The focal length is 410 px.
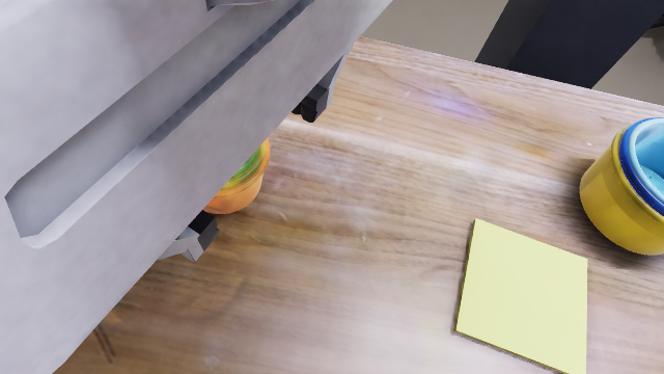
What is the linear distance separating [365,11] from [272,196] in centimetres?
15.3

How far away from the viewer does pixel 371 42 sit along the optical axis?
353 millimetres

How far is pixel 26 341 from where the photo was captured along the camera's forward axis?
75 millimetres

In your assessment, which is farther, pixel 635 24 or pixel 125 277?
pixel 635 24

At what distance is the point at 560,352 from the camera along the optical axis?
0.234 meters

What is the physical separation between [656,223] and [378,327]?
17.8cm

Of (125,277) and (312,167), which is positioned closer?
(125,277)

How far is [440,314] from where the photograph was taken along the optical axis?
0.794 ft

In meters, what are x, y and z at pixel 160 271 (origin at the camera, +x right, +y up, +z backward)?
(-0.099, -0.049, -0.235)

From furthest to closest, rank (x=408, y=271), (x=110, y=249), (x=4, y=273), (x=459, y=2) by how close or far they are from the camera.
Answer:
(x=459, y=2), (x=408, y=271), (x=110, y=249), (x=4, y=273)

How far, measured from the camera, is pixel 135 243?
0.294 feet

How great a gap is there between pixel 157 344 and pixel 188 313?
2.1 centimetres

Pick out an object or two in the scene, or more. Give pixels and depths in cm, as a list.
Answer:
- orange container (248, 192): 24.0 cm
- yellow container (617, 196): 25.6 cm
- dark blue container (654, 201): 23.6 cm
- sticky note (549, 294): 25.1 cm

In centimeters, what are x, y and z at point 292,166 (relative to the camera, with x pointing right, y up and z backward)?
(-2.8, 1.4, -28.0)

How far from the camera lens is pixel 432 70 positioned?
0.345 m

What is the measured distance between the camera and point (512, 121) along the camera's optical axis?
1.072ft

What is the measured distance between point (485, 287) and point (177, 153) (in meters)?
0.217

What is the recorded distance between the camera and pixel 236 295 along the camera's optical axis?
23.3 centimetres
